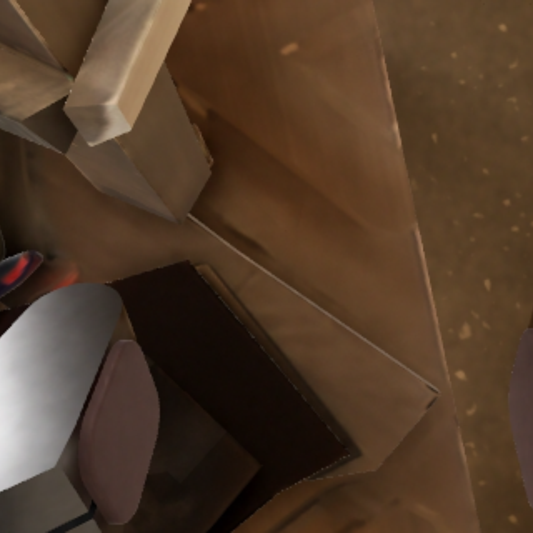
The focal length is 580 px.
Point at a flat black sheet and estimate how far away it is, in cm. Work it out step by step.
Location: (175, 317)
Edge pixels: (182, 261), (278, 492)
Span in pixels = √((278 - 182)² + (492 - 261)²) = 250 px
Real span ≈ 13.2 cm
Distance = focal length · real span / span in pixels = 580 · 13.2 / 250 = 30.6 cm
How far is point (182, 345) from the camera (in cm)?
30.0
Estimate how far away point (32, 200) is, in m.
0.305
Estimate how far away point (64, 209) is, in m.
0.305
